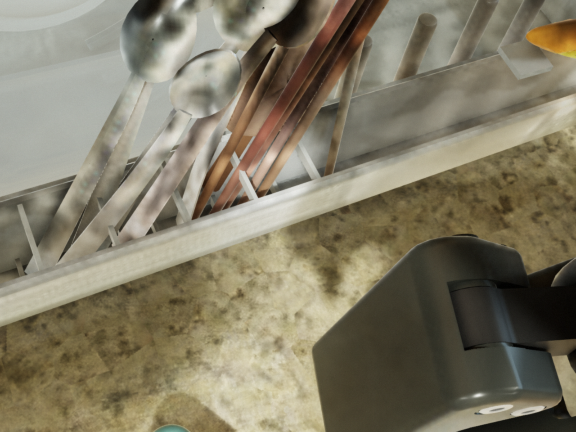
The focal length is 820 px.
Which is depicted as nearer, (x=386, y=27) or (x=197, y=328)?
(x=197, y=328)

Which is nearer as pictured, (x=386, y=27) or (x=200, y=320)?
(x=200, y=320)

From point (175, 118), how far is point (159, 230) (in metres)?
0.10

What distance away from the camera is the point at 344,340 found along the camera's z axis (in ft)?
0.51

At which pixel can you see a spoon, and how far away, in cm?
[213,85], 32.3 cm

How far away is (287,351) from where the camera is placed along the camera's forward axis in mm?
446

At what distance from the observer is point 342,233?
49.2 centimetres

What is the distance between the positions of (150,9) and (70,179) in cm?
10.5

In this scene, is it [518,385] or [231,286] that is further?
[231,286]

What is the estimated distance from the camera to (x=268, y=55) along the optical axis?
14.52 inches

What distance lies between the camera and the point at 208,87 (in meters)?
0.32

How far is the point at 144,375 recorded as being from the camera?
427 millimetres

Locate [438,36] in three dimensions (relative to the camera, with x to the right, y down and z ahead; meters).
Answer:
(0.105, -0.125, 0.569)

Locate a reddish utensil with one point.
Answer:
(286, 95)

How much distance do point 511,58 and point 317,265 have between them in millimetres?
158

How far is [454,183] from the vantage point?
1.724 feet

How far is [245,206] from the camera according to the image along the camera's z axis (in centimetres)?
38.0

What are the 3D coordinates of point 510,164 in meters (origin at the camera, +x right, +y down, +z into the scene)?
(0.147, -0.034, 0.541)

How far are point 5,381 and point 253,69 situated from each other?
216 millimetres
